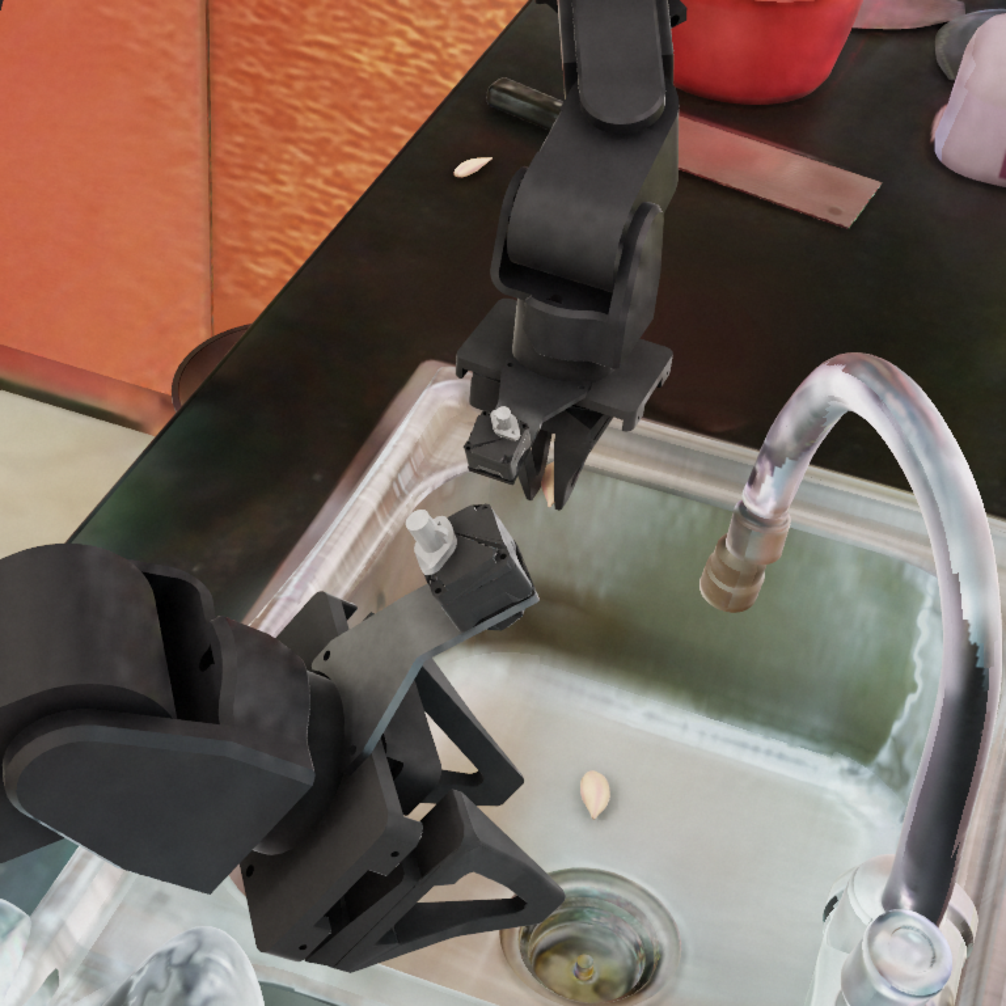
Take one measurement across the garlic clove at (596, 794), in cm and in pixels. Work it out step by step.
Real size ≈ 2.6 cm
Edges: (586, 772), (603, 807)
Size in pixels = sqrt((603 - 586)^2 + (807 - 772)^2) = 39 px
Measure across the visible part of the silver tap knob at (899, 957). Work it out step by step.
Real size ≈ 4.0 cm
Edges: (847, 957), (952, 957)
Size in pixels = 952 - 847 = 105 px
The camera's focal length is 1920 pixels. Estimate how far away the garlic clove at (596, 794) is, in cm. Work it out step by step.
Depth = focal length * real size / size in pixels = 1920 * 2.6 / 39 = 128.0 cm
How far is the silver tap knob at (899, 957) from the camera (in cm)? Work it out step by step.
Depth = focal length * real size / size in pixels = 1920 * 4.0 / 105 = 73.1 cm
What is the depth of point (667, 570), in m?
1.205
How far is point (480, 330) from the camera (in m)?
1.028
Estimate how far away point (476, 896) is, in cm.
114.9
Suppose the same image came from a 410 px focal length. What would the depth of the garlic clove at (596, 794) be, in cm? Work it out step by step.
Depth = focal length * real size / size in pixels = 410 * 2.6 / 39 = 27.3 cm
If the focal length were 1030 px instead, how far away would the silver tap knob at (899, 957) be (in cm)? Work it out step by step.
Depth = focal length * real size / size in pixels = 1030 * 4.0 / 105 = 39.2 cm
